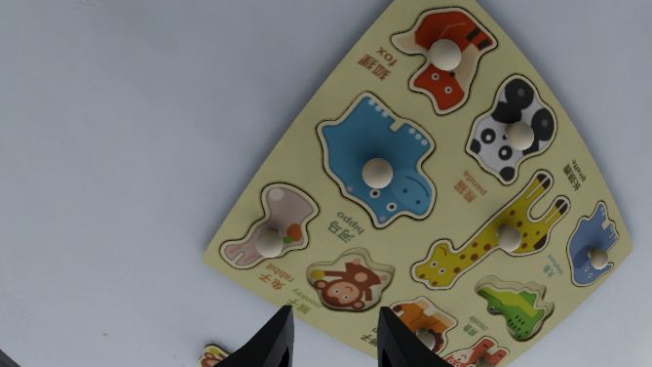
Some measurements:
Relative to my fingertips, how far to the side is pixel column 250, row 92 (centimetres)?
left by 3.7 centimetres

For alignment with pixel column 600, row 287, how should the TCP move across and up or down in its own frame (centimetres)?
right by 20.0 centimetres and down by 4.1 centimetres

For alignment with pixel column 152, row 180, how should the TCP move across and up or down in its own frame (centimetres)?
left by 9.3 centimetres and up by 3.5 centimetres

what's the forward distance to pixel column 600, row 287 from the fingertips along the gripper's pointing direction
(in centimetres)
approximately 6.0 centimetres

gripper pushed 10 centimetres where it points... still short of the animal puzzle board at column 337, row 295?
no

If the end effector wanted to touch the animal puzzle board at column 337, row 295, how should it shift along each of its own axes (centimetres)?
right by 0.1 centimetres, down by 3.2 centimetres and forward by 5.4 centimetres

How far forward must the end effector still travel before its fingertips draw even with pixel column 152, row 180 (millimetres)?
approximately 54 millimetres

